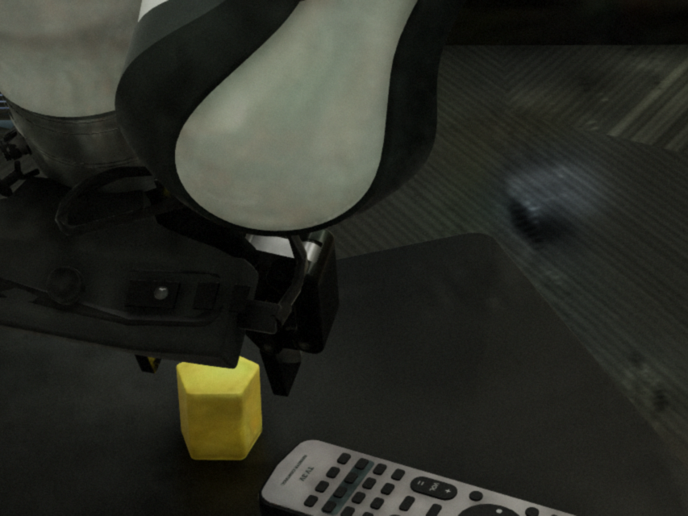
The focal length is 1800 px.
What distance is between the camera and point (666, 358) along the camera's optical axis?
2.398m

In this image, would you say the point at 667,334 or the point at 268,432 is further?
the point at 667,334

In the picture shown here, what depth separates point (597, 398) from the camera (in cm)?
90.5

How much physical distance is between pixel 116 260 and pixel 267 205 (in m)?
0.124

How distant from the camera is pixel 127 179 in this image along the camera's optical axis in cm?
68.5

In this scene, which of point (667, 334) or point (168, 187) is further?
point (667, 334)

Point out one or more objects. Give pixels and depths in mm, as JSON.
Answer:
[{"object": "yellow block", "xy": [218, 397], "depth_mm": 847}]

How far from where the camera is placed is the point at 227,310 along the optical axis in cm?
65.1

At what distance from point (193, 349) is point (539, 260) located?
1996 mm

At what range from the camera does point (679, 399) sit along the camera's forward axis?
231.8cm

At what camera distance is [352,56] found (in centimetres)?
52.5

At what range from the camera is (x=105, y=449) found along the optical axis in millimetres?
876

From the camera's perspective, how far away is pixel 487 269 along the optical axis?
100.9 centimetres

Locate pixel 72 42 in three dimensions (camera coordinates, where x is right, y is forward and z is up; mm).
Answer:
(-95, 631, 76)

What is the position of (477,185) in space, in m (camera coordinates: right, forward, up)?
(0.209, 2.813, 0.114)

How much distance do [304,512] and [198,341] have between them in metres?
0.136

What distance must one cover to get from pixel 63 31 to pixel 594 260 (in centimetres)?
204.6

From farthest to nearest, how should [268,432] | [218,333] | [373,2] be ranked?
[268,432] → [218,333] → [373,2]
